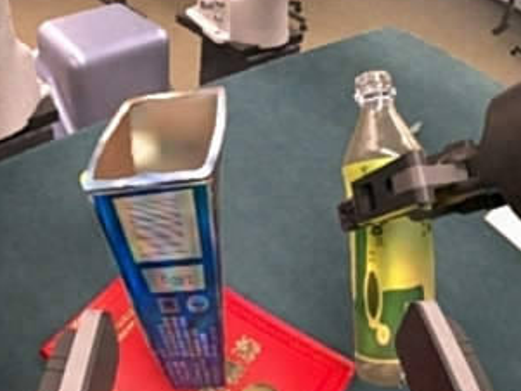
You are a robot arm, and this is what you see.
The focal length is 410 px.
What's the grasp width for the long carton box at <177, 303>? (Unit: mm)
Answer: 45
Depth reading at the long carton box at <177, 303>? (Unit: mm)
Answer: 188
